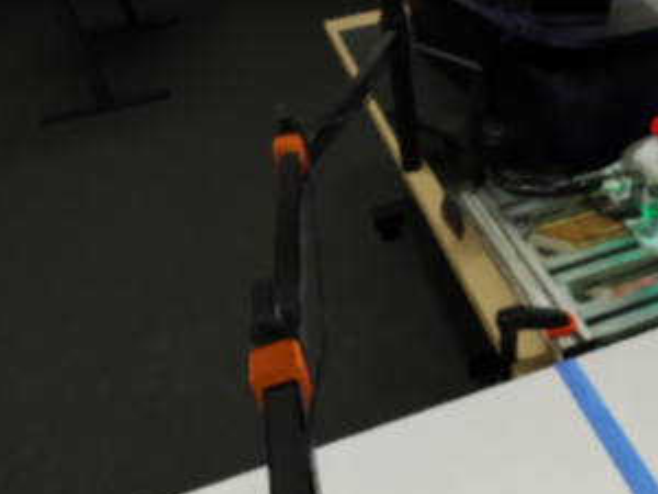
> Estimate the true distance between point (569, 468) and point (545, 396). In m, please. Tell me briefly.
Estimated: 0.066 meters.
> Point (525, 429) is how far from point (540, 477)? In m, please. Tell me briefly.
Approximately 0.042 meters.
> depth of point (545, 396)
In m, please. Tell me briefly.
Looks like 0.529 meters.
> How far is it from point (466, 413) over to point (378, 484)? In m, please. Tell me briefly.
About 0.100 meters, straight-line.
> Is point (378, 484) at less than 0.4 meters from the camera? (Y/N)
N
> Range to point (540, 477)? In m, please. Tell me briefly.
It's 0.484 meters away.
